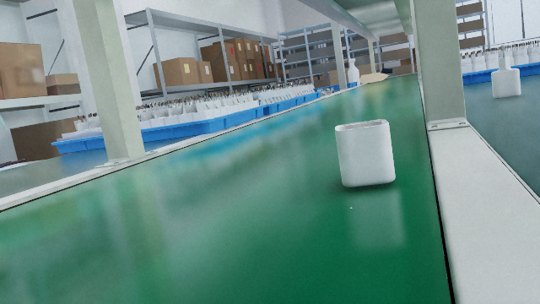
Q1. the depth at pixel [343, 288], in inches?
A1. 5.8 inches

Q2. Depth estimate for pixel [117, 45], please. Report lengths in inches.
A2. 23.5 inches

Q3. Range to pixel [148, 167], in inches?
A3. 21.7 inches

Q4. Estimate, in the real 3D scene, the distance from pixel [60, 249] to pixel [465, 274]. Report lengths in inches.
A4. 9.0 inches

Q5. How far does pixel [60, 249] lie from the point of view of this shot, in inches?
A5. 9.9 inches

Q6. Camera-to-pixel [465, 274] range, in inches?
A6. 5.1 inches

